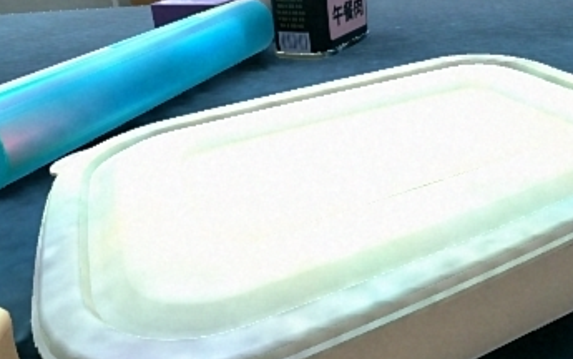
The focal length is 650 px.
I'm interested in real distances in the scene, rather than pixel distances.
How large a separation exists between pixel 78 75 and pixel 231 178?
201mm

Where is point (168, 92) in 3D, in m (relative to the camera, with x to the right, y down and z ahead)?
(-0.073, -0.055, 0.420)

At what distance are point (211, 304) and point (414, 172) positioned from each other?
0.242 feet

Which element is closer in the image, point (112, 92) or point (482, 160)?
point (482, 160)

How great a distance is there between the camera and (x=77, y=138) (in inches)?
13.99

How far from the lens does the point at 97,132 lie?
0.370m

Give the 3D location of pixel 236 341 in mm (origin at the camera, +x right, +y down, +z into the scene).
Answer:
(-9, 29, 122)

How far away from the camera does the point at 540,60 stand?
440 millimetres

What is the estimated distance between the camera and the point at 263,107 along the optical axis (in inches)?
9.62

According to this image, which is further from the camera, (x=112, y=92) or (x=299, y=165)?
(x=112, y=92)

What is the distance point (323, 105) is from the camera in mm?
231

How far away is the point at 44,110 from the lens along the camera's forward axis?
1.095ft

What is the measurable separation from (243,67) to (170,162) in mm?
316

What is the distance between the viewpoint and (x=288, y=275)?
0.138 metres

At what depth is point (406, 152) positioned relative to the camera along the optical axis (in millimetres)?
193

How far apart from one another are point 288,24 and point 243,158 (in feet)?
1.049
